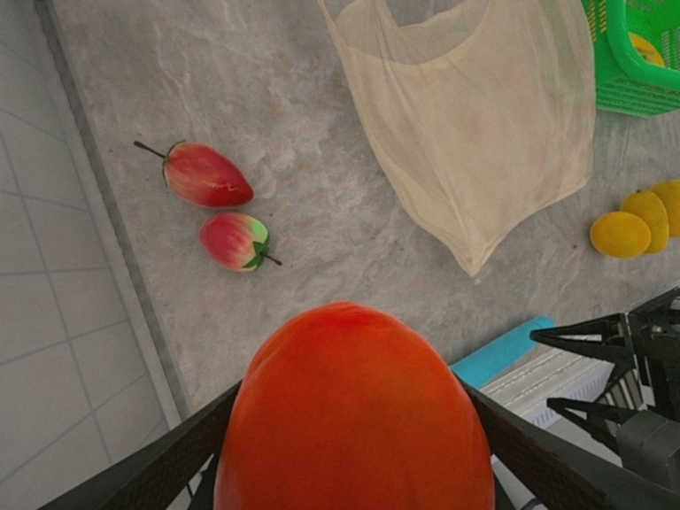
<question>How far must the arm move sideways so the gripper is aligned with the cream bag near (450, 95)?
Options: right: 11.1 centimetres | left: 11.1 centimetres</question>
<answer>right: 11.1 centimetres</answer>
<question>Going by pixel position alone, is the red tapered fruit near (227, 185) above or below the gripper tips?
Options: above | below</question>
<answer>above</answer>
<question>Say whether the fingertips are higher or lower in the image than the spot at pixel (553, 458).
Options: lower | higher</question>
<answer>higher</answer>
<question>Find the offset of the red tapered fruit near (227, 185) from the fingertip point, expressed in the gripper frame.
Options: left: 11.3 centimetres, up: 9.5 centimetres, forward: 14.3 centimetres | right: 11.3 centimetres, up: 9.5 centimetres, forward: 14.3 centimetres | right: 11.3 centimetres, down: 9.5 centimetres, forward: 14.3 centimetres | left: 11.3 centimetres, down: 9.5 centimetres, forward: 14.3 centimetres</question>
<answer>left: 11.3 centimetres, up: 9.5 centimetres, forward: 14.3 centimetres</answer>
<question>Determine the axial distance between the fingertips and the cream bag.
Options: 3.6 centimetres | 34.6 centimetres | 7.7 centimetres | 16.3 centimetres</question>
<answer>16.3 centimetres</answer>
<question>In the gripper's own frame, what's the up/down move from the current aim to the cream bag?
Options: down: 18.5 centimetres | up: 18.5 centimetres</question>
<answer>up: 18.5 centimetres</answer>
